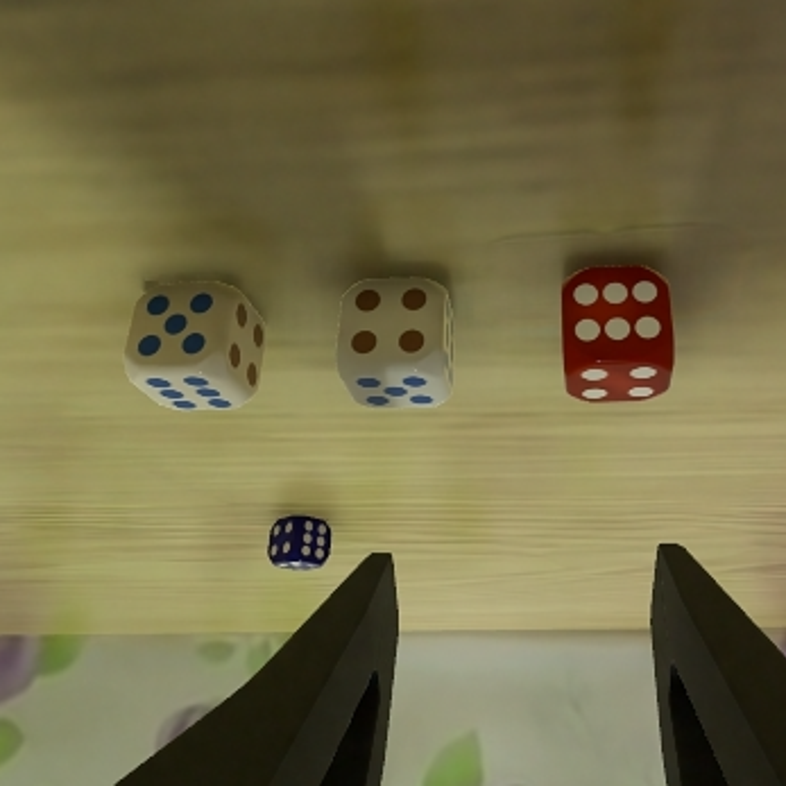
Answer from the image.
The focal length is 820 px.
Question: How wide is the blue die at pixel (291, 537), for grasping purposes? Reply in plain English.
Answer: Probably around 1.6 cm.

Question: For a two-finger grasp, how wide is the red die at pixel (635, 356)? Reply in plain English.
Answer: Just about 1.4 cm.

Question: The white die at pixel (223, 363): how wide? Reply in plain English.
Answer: Probably around 1.8 cm.

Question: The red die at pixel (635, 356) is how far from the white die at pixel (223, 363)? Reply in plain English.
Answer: ~5.2 cm

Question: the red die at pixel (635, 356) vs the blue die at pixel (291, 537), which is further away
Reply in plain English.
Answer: It would be the blue die.

